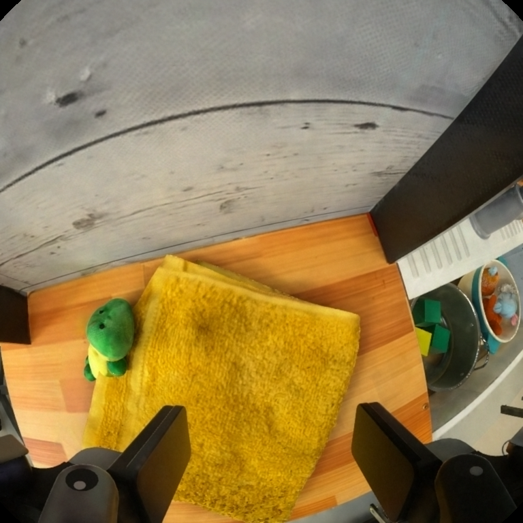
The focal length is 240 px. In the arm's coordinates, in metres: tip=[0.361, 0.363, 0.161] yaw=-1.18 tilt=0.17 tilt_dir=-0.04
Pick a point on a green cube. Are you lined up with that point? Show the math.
Green cube: pixel (436, 342)
Spot straight below the gripper: (258, 386)
Offset right in the picture ≈ 0.225 m
Offset up in the picture ≈ 0.005 m
Picture right, in the arm's axes = (cos(yaw), sin(yaw)) = (cos(-1.18), sin(-1.18)) = (0.381, -0.925)
Picture up, in the arm's axes = (-sin(yaw), cos(yaw)) = (0.925, 0.381)
Move = offset right * picture right + offset up * picture up = 0.225 * (0.381, -0.925) + 0.005 * (0.925, 0.381) = (0.090, -0.206) m
New position = tip + move = (0.361, 0.363) + (0.090, -0.206) = (0.451, 0.157) m
Length of the move = sqrt(0.090^2 + (-0.206)^2) = 0.225 m
Lined up (within 0.02 m)? 0.225 >= 0.02, so no
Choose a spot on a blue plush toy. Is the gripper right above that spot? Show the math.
Blue plush toy: pixel (504, 310)
Spot straight below the gripper: (258, 386)
Offset right in the picture ≈ 0.363 m
Offset up in the picture ≈ 0.029 m
Picture right, in the arm's axes = (cos(yaw), sin(yaw)) = (cos(-1.18), sin(-1.18)) = (0.381, -0.925)
Picture up, in the arm's axes = (-sin(yaw), cos(yaw)) = (0.925, 0.381)
Move = offset right * picture right + offset up * picture up = 0.363 * (0.381, -0.925) + 0.029 * (0.925, 0.381) = (0.165, -0.325) m
New position = tip + move = (0.361, 0.363) + (0.165, -0.325) = (0.526, 0.038) m
Length of the move = sqrt(0.165^2 + (-0.325)^2) = 0.364 m
Lined up (within 0.02 m)? 0.364 >= 0.02, so no
